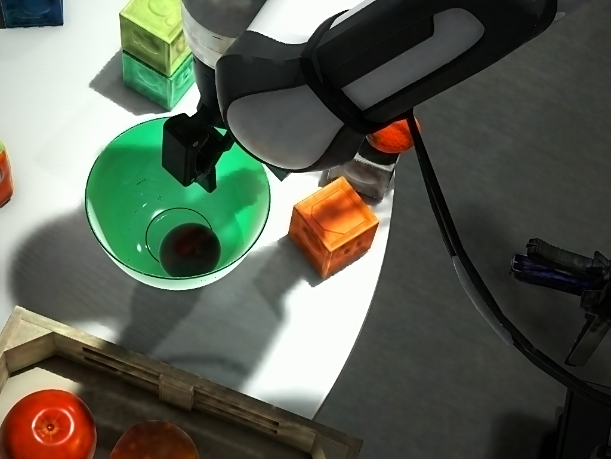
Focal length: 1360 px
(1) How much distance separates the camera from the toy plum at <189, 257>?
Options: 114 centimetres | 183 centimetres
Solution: 114 centimetres
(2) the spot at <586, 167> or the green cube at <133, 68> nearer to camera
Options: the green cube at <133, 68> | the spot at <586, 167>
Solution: the green cube at <133, 68>
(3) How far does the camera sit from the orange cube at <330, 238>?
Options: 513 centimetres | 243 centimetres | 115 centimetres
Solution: 115 centimetres
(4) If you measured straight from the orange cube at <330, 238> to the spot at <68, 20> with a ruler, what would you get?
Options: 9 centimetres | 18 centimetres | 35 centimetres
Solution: 35 centimetres
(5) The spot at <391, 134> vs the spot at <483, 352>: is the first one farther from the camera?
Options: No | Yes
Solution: No
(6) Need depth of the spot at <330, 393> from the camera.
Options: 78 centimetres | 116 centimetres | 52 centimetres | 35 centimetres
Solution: 116 centimetres
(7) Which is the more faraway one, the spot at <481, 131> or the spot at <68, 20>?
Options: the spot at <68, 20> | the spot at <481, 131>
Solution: the spot at <481, 131>
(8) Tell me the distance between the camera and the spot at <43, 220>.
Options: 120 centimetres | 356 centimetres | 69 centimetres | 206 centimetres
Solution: 120 centimetres
